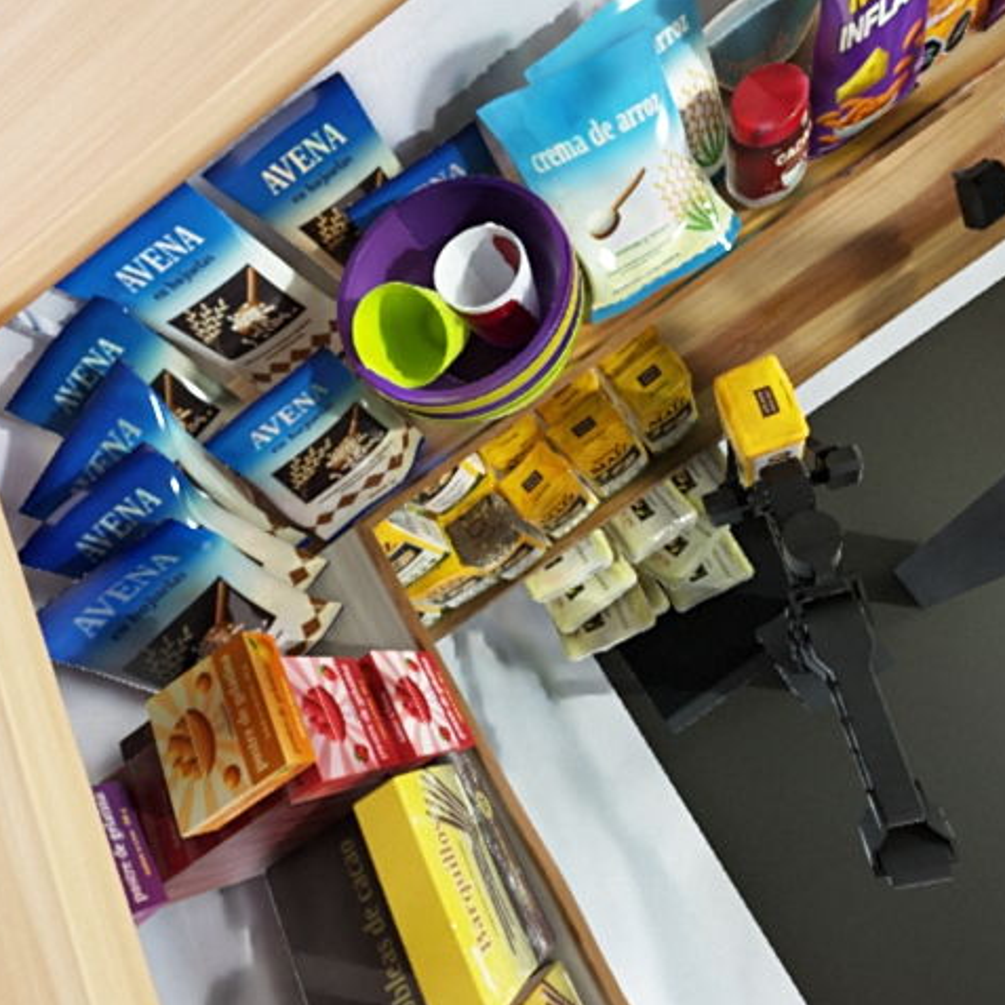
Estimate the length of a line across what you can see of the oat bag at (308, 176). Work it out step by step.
True span ~ 14.8 cm
Edge pixels: (270, 227), (362, 105)
Span in the image = sqrt((362 - 270)**2 + (227 - 105)**2) = 153 px
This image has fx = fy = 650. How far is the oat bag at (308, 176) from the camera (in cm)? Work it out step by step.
Depth = focal length * true span / span in the image = 650 * 14.8 / 153 = 62.9 cm
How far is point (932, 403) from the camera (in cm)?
209.1
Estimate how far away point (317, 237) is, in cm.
67.4
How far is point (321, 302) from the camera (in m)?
0.719
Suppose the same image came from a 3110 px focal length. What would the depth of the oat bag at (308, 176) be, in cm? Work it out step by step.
Depth = focal length * true span / span in the image = 3110 * 14.8 / 153 = 300.8 cm
